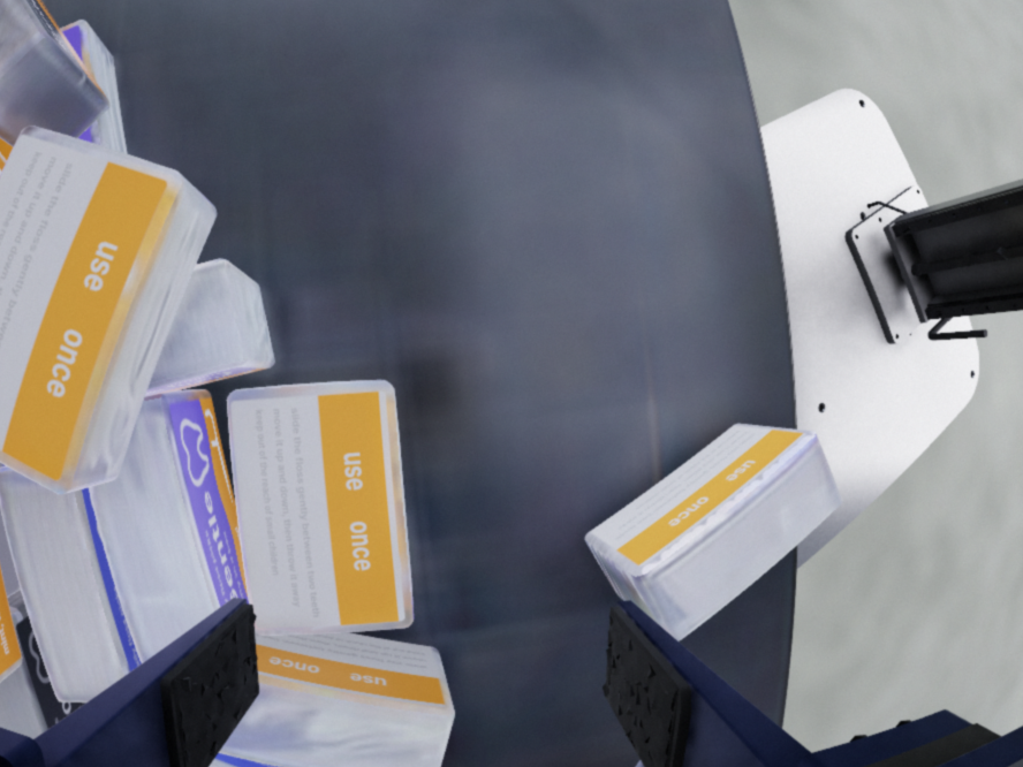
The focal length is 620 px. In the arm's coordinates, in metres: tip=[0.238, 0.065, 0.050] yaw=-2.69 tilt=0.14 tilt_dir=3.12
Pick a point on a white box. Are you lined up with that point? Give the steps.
White box: pixel (302, 469)
Where the gripper would land: (407, 549)
Gap right in the picture ≈ -0.037 m
Gap up in the picture ≈ 0.038 m
Picture right, in the arm's axes = (cos(yaw), sin(yaw)) = (cos(-2.69), sin(-2.69)) = (-0.900, -0.436)
Picture up, in the arm's axes = (-sin(yaw), cos(yaw)) = (0.436, -0.900)
Move = gap right * picture right + gap up * picture up = -0.037 * (-0.900, -0.436) + 0.038 * (0.436, -0.900) = (0.050, -0.018) m
New position = tip + move = (0.238, 0.065) + (0.050, -0.018) = (0.288, 0.047) m
Length of the move = sqrt(0.050^2 + (-0.018)^2) = 0.053 m
Lined up (within 0.02 m)? 0.053 >= 0.02, so no
